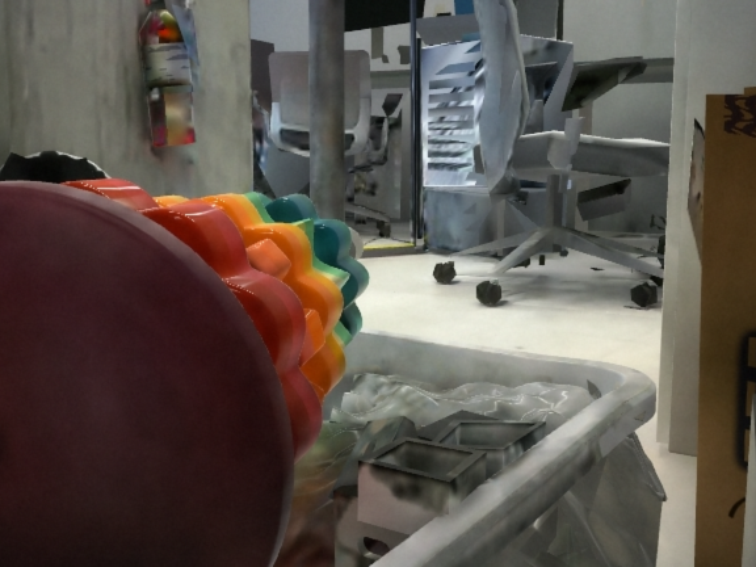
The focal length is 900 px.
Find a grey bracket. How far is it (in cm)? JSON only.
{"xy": [387, 483], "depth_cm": 30.8}
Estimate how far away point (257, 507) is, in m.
0.242
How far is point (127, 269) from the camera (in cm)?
23.3
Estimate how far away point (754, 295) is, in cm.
75.6
